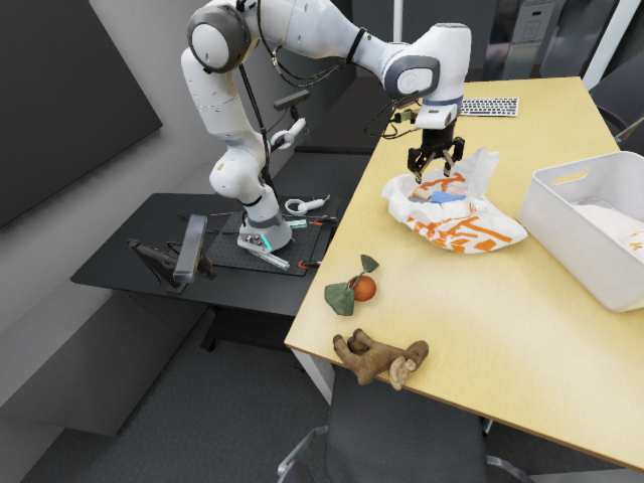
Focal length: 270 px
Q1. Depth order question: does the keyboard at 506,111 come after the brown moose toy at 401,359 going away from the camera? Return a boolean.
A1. true

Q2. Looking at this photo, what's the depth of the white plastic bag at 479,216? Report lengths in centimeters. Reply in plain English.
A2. About 76.4 cm from the camera.

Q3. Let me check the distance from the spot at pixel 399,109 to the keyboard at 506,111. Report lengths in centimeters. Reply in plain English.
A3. Looks like 53.2 cm.

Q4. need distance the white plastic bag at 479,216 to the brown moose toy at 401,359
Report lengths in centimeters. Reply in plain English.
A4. About 46.9 cm, straight-line.

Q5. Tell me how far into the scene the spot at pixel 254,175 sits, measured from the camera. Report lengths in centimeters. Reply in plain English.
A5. 78.7 cm.

